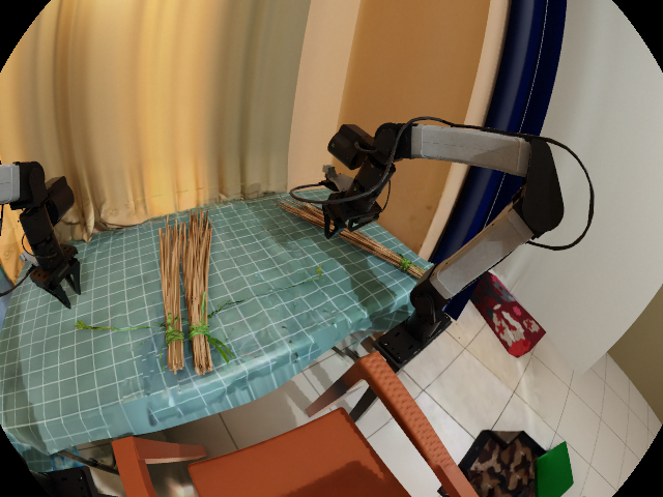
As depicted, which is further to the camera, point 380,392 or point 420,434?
point 380,392

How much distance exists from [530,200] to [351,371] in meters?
0.442

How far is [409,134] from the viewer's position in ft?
1.158

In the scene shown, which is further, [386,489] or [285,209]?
[285,209]

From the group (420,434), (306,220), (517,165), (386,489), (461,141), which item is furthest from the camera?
(306,220)

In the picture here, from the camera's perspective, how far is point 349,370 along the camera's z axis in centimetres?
49.2

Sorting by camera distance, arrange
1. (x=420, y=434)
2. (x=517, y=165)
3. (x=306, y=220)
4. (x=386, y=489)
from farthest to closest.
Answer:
1. (x=306, y=220)
2. (x=386, y=489)
3. (x=420, y=434)
4. (x=517, y=165)

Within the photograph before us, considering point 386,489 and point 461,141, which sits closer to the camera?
point 461,141

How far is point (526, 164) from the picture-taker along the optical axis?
0.266m

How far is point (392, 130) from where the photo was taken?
0.359 meters

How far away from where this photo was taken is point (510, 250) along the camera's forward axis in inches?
12.93

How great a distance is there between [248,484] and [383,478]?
0.286m

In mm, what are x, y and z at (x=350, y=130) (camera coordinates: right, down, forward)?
(34, -208, 425)

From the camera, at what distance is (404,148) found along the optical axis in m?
0.367

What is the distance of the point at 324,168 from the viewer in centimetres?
51.8

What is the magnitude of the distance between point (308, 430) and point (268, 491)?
17.2cm

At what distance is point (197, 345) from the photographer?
15.32 inches

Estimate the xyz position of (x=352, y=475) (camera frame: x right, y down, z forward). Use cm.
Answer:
(4.5, 48.3, 39.8)

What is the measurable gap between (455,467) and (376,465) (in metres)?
0.195

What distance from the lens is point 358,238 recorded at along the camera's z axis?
760 millimetres

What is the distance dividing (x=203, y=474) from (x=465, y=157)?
751 mm

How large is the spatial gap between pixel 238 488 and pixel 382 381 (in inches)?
14.87

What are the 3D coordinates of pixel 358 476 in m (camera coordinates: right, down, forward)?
(0.058, 0.486, 0.397)
